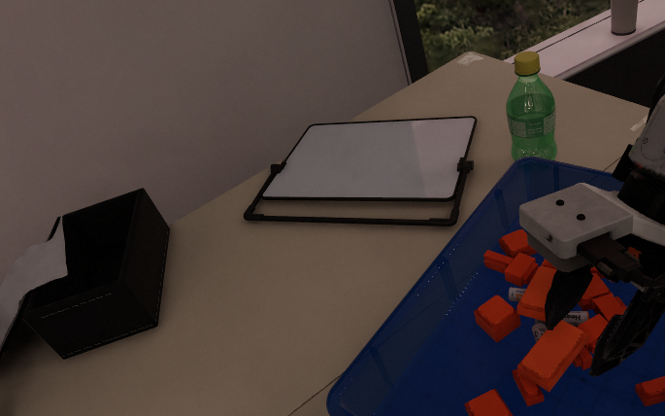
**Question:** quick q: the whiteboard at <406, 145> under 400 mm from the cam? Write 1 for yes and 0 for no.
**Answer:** 0

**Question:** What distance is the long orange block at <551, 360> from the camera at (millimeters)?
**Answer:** Approximately 458 mm.

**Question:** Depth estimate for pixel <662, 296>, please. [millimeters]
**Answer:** The depth is 338 mm.

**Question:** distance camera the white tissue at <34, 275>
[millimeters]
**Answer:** It's about 683 mm away.

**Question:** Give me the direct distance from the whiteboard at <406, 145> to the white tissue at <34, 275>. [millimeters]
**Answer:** Somewhere around 519 mm.

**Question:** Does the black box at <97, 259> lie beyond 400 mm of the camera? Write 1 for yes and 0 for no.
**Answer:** 1

